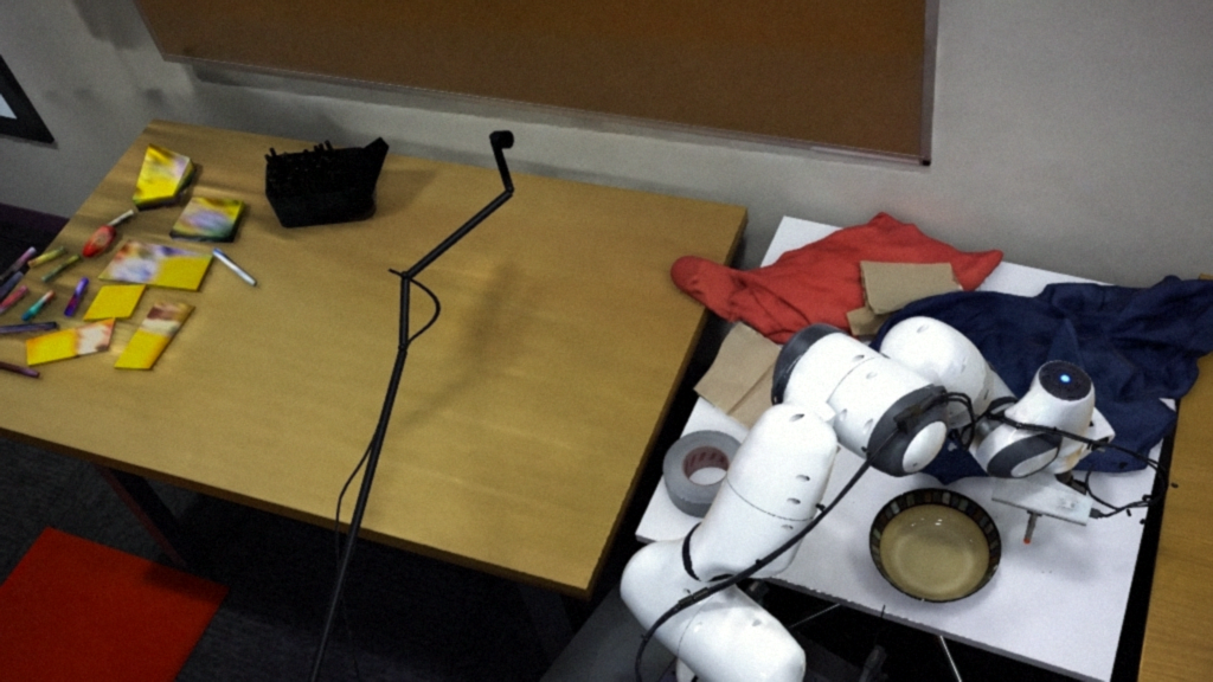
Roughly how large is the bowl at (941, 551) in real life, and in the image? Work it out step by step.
Actual size ≈ 19.9 cm
Edges: (869, 545), (1000, 545)
Size in the image = 1000 − 869 = 131 px
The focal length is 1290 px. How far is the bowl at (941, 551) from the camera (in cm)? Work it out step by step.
Distance from the camera = focal length × actual size ÷ size in the image = 1290 × 19.9 ÷ 131 = 196.0 cm
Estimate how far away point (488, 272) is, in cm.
254.3
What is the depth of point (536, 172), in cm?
283.3
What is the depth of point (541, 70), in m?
2.526
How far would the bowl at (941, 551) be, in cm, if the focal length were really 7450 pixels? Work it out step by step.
Distance from the camera = focal length × actual size ÷ size in the image = 7450 × 19.9 ÷ 131 = 1131.7 cm
